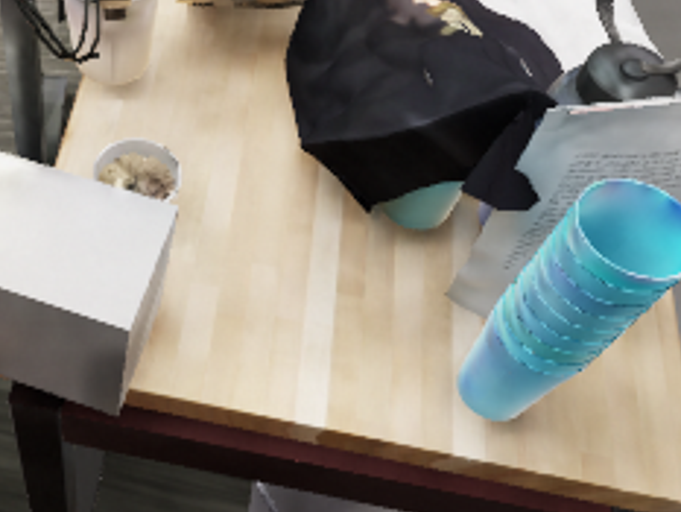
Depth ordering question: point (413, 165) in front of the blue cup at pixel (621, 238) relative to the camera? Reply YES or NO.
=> NO
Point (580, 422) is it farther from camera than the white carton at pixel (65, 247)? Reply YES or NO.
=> YES
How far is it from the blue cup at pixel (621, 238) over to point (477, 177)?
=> About 10.9 cm.
